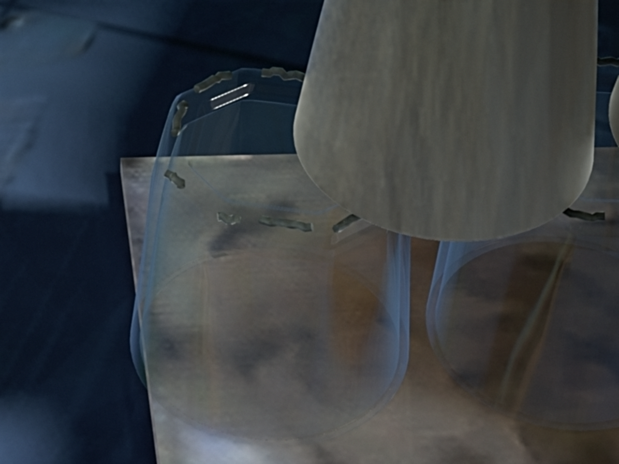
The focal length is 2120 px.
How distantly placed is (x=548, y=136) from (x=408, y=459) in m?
0.099

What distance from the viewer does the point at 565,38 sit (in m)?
0.472

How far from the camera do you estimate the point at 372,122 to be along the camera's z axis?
482 millimetres

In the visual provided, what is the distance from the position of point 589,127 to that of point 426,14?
0.199 ft

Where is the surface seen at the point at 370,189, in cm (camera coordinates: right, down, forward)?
(1.4, -1.0, 49.1)

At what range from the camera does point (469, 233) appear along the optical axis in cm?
49.2

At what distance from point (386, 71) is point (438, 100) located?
1.3 cm

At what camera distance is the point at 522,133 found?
0.480 metres

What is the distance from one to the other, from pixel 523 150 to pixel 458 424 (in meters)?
0.093

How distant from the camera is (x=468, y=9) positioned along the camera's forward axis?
1.504 ft

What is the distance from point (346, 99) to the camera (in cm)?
48.6

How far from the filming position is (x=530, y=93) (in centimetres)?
47.4

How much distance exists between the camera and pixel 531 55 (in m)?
0.468

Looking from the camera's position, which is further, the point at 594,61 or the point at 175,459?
the point at 175,459

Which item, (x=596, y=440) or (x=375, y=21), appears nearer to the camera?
(x=375, y=21)

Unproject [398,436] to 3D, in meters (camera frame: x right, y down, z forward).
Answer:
(0.023, 0.052, 0.541)

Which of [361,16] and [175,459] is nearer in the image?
[361,16]
